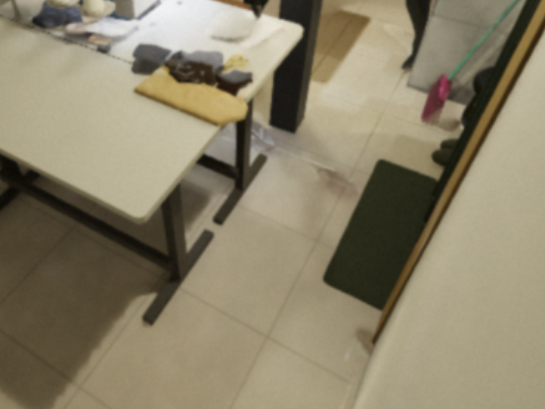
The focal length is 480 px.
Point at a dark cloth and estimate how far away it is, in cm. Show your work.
Position in the image: (191, 68)
Endpoints: (168, 68), (223, 68)
Apparent size = 223 - 168 = 55 px
Actual size ≈ 17.8 cm
Depth = focal length * actual size / apparent size = 480 * 17.8 / 55 = 155.3 cm
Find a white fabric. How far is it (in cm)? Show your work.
Position in the image: (241, 25)
Endpoints: (208, 24), (256, 24)
Apparent size = 256 - 208 = 48 px
Actual size ≈ 18.1 cm
Depth = focal length * actual size / apparent size = 480 * 18.1 / 48 = 181.0 cm
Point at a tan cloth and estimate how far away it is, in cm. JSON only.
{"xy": [204, 101], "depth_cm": 141.6}
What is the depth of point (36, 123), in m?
1.381
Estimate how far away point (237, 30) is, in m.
1.671
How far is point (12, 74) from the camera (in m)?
1.549
